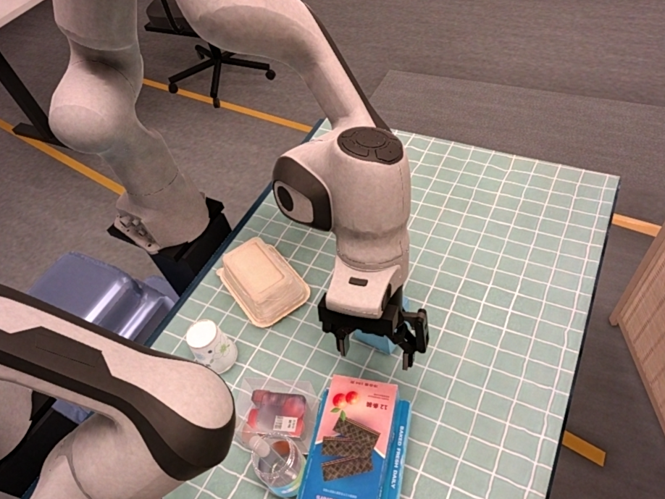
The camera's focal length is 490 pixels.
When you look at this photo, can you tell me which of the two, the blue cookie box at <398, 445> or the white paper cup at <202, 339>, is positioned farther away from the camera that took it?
the white paper cup
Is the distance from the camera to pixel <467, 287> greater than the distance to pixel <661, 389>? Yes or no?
no
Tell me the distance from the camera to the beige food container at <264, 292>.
87.7 cm
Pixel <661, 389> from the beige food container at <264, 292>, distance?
117.8 cm
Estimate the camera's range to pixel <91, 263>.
102.9 cm
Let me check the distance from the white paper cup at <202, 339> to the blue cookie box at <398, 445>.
35.7 cm
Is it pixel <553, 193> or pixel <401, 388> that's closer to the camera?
pixel <401, 388>
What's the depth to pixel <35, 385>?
34.2 cm
